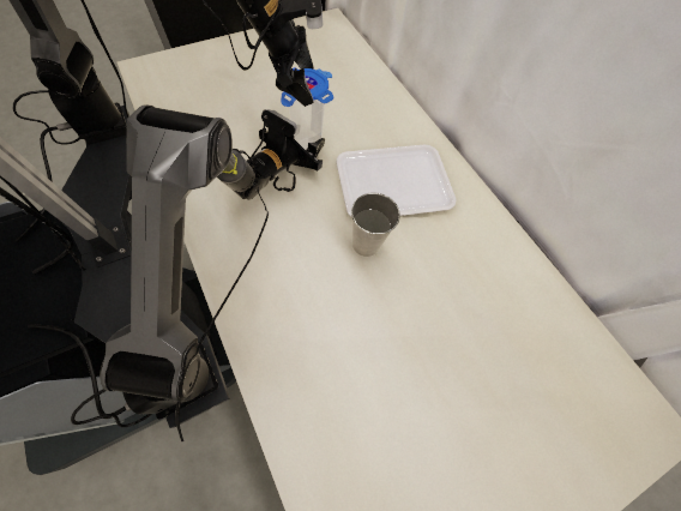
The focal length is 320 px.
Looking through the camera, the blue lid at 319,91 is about 62.6 cm away.
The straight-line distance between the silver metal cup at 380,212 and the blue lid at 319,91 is 26.2 cm.
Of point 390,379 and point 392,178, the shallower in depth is point 390,379.
